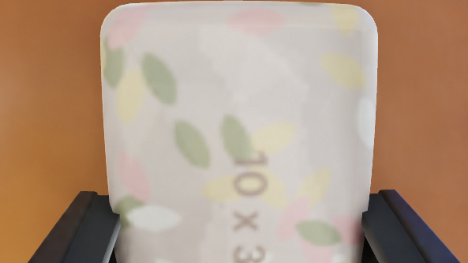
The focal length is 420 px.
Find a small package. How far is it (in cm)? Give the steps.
Pixel: (244, 228)
Opposite edges: (109, 201), (368, 201)
Size in pixels = 368 - 109 = 259 px
Physical size ≈ 5.8 cm
Depth = focal length × physical size / size in pixels = 420 × 5.8 / 259 = 9.4 cm
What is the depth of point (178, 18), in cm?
8.0
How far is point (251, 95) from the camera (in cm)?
8.3
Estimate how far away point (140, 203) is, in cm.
8.8
